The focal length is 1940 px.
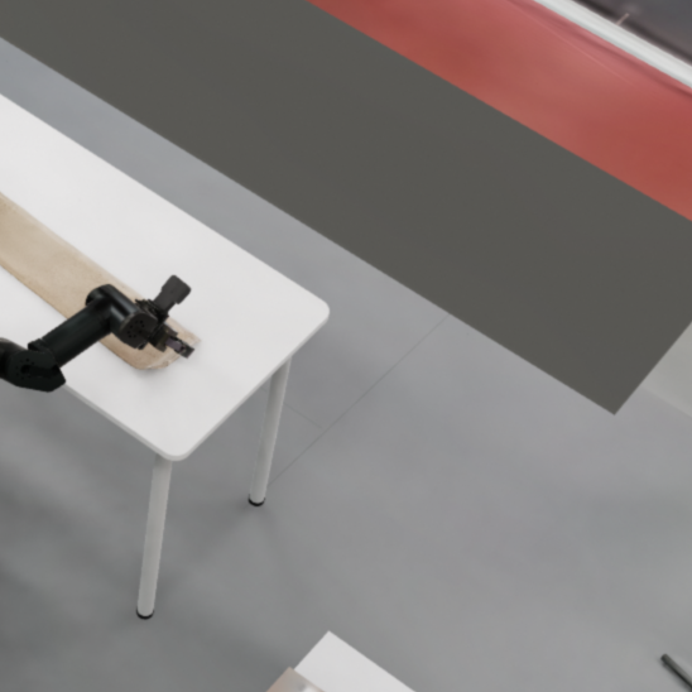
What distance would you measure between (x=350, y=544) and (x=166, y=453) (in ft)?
3.283

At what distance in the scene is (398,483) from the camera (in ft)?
17.254

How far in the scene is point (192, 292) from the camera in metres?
4.536

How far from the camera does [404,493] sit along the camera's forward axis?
5240 millimetres

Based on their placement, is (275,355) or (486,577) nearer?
(275,355)

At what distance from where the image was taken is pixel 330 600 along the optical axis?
4977 millimetres

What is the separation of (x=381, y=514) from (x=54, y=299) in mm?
1196

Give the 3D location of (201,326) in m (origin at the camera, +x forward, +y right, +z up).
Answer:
(4.473, -0.334, 0.045)

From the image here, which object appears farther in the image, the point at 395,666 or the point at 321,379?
the point at 321,379

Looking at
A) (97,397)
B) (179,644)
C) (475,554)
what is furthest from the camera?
(475,554)

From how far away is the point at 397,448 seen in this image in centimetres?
533.6

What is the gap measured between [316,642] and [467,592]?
43.9 cm

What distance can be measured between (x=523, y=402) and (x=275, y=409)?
97.0 cm

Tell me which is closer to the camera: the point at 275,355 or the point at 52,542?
the point at 275,355

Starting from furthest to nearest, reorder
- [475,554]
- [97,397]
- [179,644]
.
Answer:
[475,554]
[179,644]
[97,397]

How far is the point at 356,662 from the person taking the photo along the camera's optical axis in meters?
4.866

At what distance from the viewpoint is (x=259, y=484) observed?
5.063m

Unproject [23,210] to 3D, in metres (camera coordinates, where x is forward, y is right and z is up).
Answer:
(4.621, -0.770, 0.324)

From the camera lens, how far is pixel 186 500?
5.114 metres

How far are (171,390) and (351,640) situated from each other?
94.9cm

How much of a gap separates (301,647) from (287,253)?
1.362 m

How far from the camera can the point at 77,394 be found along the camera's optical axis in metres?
4.306

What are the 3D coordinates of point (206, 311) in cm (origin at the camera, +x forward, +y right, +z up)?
(450.5, -32.4, 8.1)
